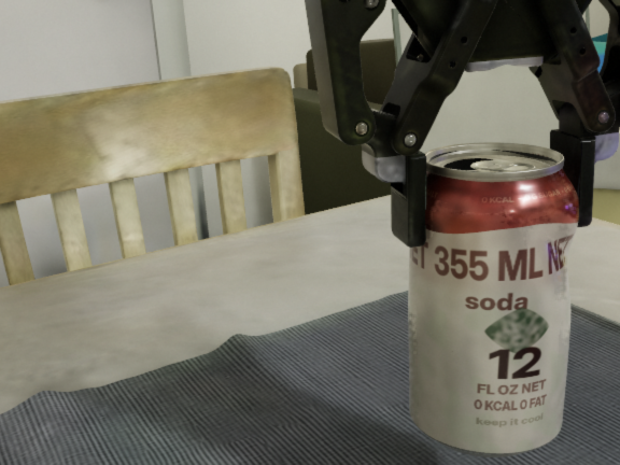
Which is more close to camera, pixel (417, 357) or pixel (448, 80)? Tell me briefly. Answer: That's pixel (448, 80).
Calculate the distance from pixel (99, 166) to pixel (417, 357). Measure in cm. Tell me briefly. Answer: My estimate is 58 centimetres.
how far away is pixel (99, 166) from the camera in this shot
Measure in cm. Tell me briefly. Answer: About 82 centimetres.
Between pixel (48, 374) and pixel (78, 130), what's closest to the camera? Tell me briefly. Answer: Pixel (48, 374).
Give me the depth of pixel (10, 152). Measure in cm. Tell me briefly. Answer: 78 centimetres from the camera.
